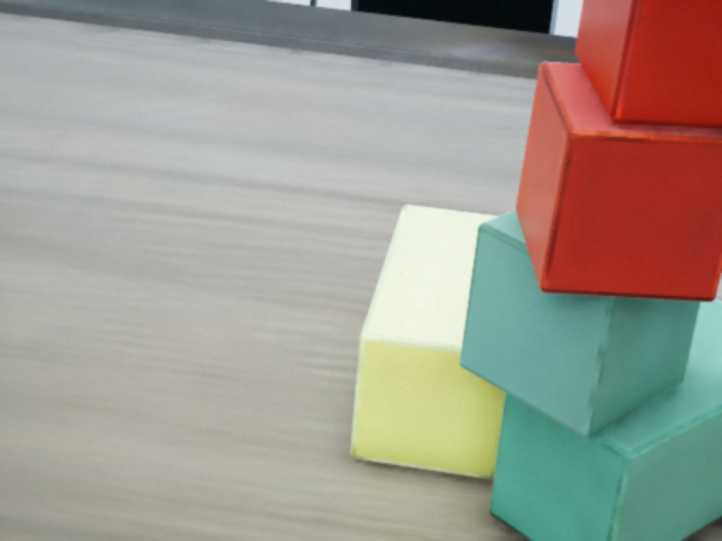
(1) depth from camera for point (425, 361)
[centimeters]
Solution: approximately 30.8 centimetres
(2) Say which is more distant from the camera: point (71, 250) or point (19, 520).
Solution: point (71, 250)
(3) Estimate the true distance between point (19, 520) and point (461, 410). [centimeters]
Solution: approximately 8.5 centimetres
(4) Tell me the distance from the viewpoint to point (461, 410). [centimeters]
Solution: approximately 31.1 centimetres
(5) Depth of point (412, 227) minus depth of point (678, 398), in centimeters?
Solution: approximately 5.5 centimetres
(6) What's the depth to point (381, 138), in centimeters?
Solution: approximately 46.4 centimetres
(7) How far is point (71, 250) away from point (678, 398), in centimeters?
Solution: approximately 16.2 centimetres
